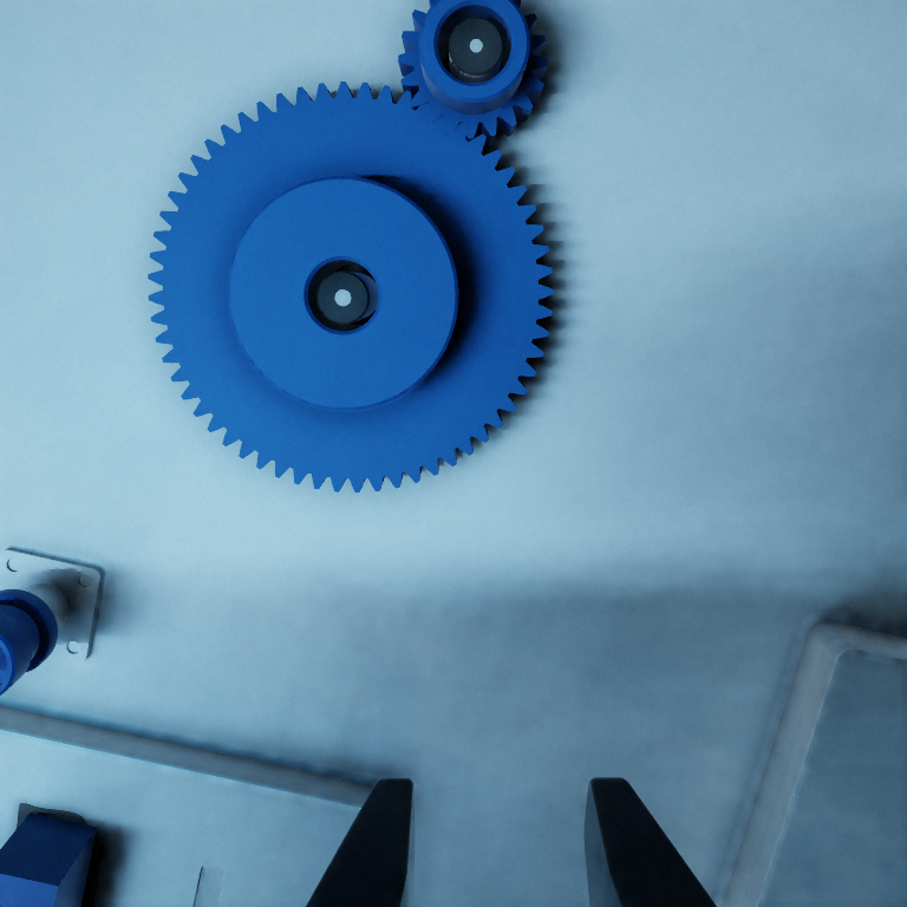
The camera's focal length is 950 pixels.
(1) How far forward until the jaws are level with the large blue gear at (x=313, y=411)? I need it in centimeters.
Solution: 5.8 cm.
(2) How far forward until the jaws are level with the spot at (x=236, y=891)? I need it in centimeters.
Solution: 3.1 cm.
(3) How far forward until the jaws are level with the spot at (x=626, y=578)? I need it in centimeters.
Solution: 5.7 cm.
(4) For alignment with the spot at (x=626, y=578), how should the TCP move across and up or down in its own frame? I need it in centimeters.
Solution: Right by 2.5 cm and down by 1.0 cm.
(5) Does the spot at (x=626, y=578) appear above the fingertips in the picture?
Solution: Yes.
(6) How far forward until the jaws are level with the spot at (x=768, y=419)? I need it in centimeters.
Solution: 6.6 cm.
